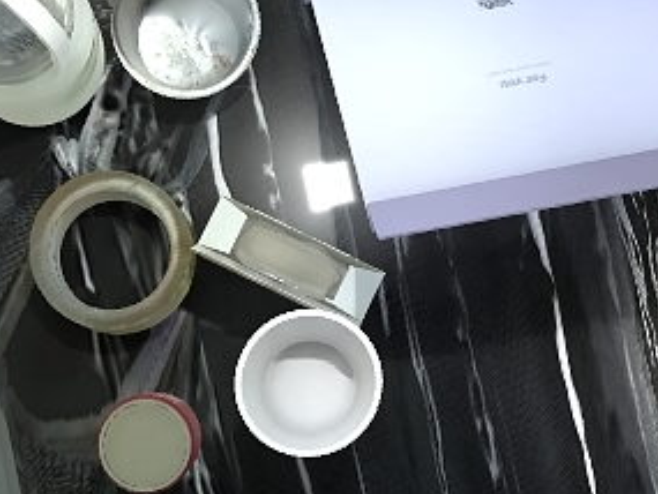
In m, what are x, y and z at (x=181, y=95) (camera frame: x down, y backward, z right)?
(-0.095, -1.085, -0.093)

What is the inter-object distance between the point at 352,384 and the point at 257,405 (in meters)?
0.065

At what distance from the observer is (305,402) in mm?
1012

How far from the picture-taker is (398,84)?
1.024 metres

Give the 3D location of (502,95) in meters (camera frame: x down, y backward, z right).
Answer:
(-0.089, -1.009, 0.102)

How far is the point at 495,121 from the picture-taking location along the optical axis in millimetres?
996

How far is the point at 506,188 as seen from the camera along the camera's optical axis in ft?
3.069

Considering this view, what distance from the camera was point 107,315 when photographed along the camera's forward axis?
107.5 centimetres

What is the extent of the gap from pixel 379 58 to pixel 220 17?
148mm

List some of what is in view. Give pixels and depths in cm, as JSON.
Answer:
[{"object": "lilac gift box", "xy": [626, 70], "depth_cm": 101.3}]

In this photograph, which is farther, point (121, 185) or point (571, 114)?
point (121, 185)

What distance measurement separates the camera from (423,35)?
1.049 meters

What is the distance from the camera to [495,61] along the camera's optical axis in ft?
3.375

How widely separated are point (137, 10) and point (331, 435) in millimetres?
321

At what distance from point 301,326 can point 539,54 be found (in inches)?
8.69

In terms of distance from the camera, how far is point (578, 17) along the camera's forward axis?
104.8 centimetres
